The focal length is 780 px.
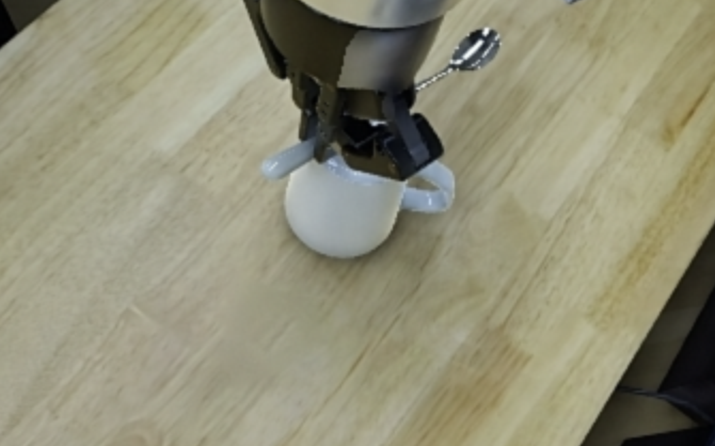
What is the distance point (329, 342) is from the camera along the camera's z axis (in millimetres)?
576

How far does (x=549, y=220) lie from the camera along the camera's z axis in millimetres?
633

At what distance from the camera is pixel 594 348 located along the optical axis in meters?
0.60

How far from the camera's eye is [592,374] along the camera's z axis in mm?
592

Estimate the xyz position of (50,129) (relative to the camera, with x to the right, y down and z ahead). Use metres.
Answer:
(-0.210, -0.063, 0.607)

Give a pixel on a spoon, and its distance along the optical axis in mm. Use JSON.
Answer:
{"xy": [468, 52], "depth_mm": 507}

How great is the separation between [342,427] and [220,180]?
20.4 cm

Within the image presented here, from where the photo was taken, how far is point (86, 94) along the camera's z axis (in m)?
0.62

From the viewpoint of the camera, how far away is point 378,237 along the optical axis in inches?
23.00

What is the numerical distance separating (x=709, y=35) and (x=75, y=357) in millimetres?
615

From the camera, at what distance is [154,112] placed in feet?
2.04

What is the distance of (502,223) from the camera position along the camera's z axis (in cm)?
62.7

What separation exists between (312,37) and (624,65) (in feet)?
1.54

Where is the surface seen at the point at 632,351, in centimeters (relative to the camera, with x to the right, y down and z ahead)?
(22.6, 10.5, 60.3)
